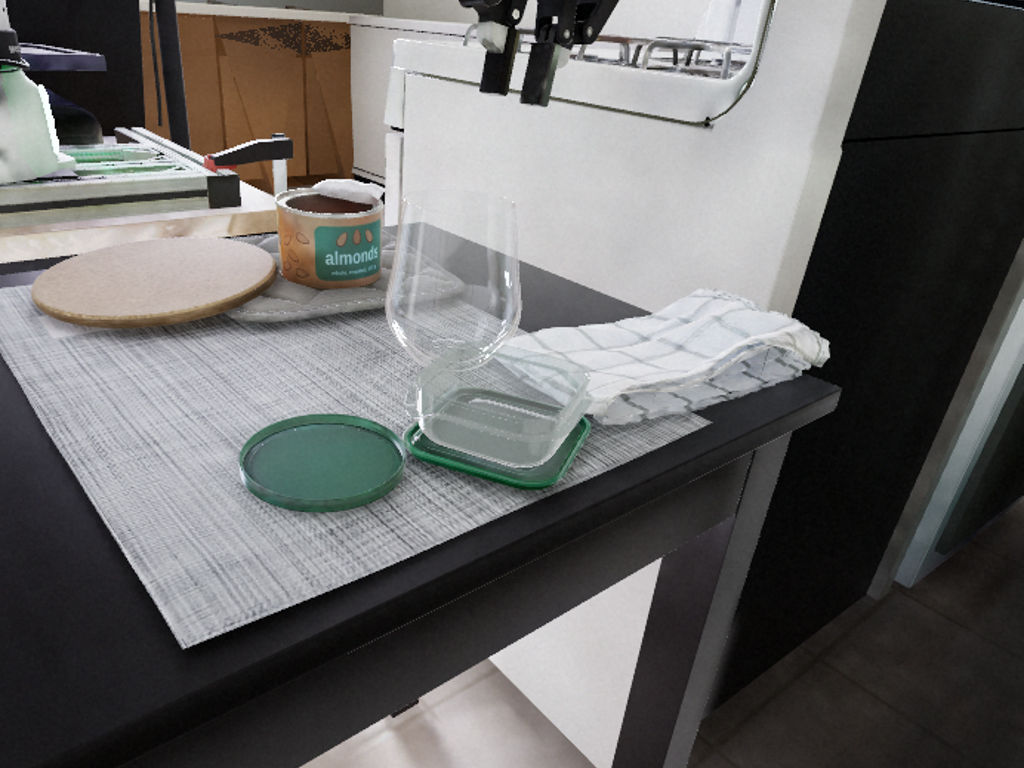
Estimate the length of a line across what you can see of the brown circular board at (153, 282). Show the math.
Physical size ~ 17.9 cm
Edges: (31, 296), (277, 269)
Size in pixels = sqrt((277 - 31)**2 + (296 - 269)**2) = 247 px
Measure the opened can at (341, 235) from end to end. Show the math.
Physical size ~ 8.1 cm
Edges: (278, 235), (381, 235)
Size in pixels = 381 - 278 = 103 px
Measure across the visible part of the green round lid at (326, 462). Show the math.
Physical size ~ 8.5 cm
Edges: (239, 462), (405, 462)
Size in pixels = 405 - 239 = 166 px
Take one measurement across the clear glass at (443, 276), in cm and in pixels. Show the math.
Physical size ~ 8.2 cm
Edges: (390, 276), (519, 276)
Size in pixels = 519 - 390 = 129 px
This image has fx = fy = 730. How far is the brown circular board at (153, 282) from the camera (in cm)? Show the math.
Distance from the camera = focal length * physical size / size in pixels = 730 * 17.9 / 247 = 52.9 cm
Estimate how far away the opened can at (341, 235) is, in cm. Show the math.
Distance from the camera = focal length * physical size / size in pixels = 730 * 8.1 / 103 = 57.4 cm
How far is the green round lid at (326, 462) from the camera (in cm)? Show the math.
Distance from the camera = focal length * physical size / size in pixels = 730 * 8.5 / 166 = 37.4 cm
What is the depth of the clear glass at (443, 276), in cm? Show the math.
Distance from the camera = focal length * physical size / size in pixels = 730 * 8.2 / 129 = 46.4 cm
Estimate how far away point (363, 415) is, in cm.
43.5
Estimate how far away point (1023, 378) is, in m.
1.239
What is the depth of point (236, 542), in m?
0.324
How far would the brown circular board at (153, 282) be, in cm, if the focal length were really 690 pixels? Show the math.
Distance from the camera = focal length * physical size / size in pixels = 690 * 17.9 / 247 = 50.0 cm
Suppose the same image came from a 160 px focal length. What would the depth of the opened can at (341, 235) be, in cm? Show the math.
Distance from the camera = focal length * physical size / size in pixels = 160 * 8.1 / 103 = 12.6 cm
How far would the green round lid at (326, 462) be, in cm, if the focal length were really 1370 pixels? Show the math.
Distance from the camera = focal length * physical size / size in pixels = 1370 * 8.5 / 166 = 70.2 cm
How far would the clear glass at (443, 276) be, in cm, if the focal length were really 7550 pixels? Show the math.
Distance from the camera = focal length * physical size / size in pixels = 7550 * 8.2 / 129 = 479.9 cm
